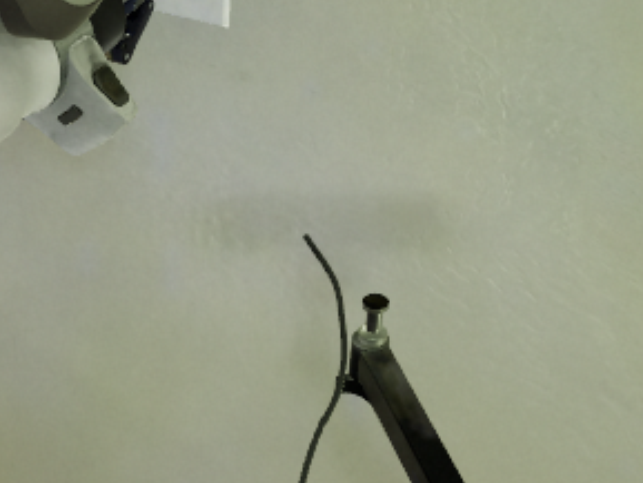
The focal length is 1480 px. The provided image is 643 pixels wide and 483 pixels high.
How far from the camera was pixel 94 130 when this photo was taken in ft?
3.421

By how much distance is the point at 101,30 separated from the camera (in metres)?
1.052

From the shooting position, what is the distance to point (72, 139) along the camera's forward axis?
1.054 meters

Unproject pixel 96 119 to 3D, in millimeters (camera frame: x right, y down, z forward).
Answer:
(-157, -86, 1035)

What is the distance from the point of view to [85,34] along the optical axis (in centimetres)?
102.3

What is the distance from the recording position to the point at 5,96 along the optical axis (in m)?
0.948

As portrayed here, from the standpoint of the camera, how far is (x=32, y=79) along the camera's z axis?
0.977 metres

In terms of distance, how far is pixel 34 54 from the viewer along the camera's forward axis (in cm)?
97.9

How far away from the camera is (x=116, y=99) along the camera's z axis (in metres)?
1.030

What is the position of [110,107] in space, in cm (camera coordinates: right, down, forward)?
(-14.7, -9.3, 102.6)

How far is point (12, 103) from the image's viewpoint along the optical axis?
95.6cm

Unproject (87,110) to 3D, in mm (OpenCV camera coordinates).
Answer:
(-163, -91, 1031)
